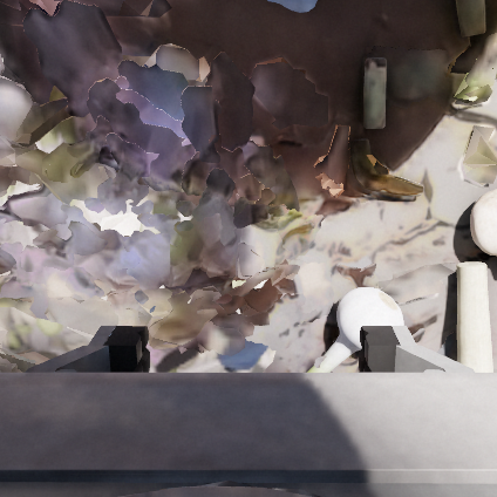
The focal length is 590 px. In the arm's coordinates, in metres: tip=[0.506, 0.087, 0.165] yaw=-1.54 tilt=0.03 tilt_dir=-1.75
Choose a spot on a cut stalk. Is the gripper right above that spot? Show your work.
Cut stalk: at (374, 102)
Going straight down, the gripper lands at: (254, 212)
Offset right in the image ~ 0.078 m
Offset up in the image ~ 0.065 m
Image right, in the arm's axes = (cos(yaw), sin(yaw)) = (cos(-1.54), sin(-1.54)) = (0.031, -1.000)
Image up, in the arm's axes = (-sin(yaw), cos(yaw)) = (1.000, 0.031)
Move = offset right * image right + offset up * image up = 0.078 * (0.031, -1.000) + 0.065 * (1.000, 0.031) = (0.067, -0.076) m
Target = tip + move = (0.506, 0.087) + (0.067, -0.076) = (0.573, 0.011) m
Distance to move = sqrt(0.067**2 + (-0.076)**2) = 0.101 m
Lined up (within 0.02 m)? 0.101 >= 0.02, so no
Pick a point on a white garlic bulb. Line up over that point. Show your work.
White garlic bulb: at (491, 229)
Going straight down, the gripper lands at: (254, 212)
Offset right in the image ~ 0.157 m
Offset up in the image ~ -0.017 m
Image right, in the arm's axes = (cos(yaw), sin(yaw)) = (cos(-1.54), sin(-1.54)) = (0.031, -1.000)
Image up, in the arm's axes = (-sin(yaw), cos(yaw)) = (1.000, 0.031)
Move = offset right * image right + offset up * image up = 0.157 * (0.031, -1.000) + (-0.017) * (1.000, 0.031) = (-0.012, -0.158) m
Target = tip + move = (0.506, 0.087) + (-0.012, -0.158) = (0.494, -0.071) m
Distance to move = sqrt((-0.012)**2 + (-0.158)**2) = 0.158 m
Lined up before the move (within 0.02 m)? 0.158 >= 0.02, so no
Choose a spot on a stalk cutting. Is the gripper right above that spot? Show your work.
Stalk cutting: at (474, 26)
Going straight down, the gripper lands at: (254, 212)
Offset right in the image ~ 0.137 m
Offset up in the image ~ 0.111 m
Image right, in the arm's axes = (cos(yaw), sin(yaw)) = (cos(-1.54), sin(-1.54)) = (0.031, -1.000)
Image up, in the arm's axes = (-sin(yaw), cos(yaw)) = (1.000, 0.031)
Move = offset right * image right + offset up * image up = 0.137 * (0.031, -1.000) + 0.111 * (1.000, 0.031) = (0.115, -0.134) m
Target = tip + move = (0.506, 0.087) + (0.115, -0.134) = (0.621, -0.047) m
Distance to move = sqrt(0.115**2 + (-0.134)**2) = 0.177 m
Lined up (within 0.02 m)? 0.177 >= 0.02, so no
